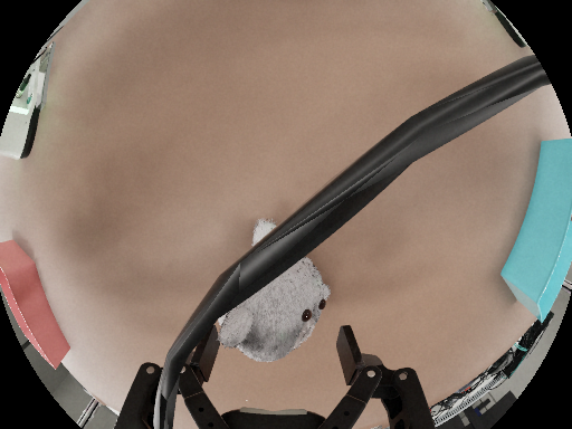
Question: Find the depth of pixel column 62, row 175.
Answer: 164 mm

Question: Find the depth of pixel column 412, row 198.
Answer: 176 mm

Question: Find the depth of pixel column 249, row 313.
Answer: 109 mm

Question: Find the depth of pixel column 241, row 202.
Answer: 176 mm

Question: Find the depth of pixel column 98, row 108.
Answer: 149 mm

Question: Find the depth of pixel column 171, row 154.
Answer: 166 mm

